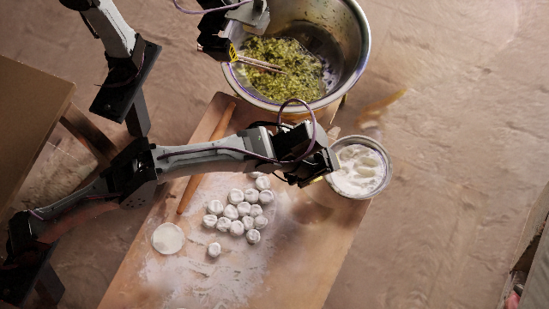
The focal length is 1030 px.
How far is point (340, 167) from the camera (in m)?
2.142
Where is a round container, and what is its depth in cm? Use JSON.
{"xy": [330, 47], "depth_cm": 239.7}
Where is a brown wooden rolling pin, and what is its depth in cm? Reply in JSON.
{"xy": [197, 178], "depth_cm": 221.2}
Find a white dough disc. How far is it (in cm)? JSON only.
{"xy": [172, 239], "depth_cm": 217.7}
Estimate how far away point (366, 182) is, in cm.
220.9
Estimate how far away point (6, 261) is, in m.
2.140
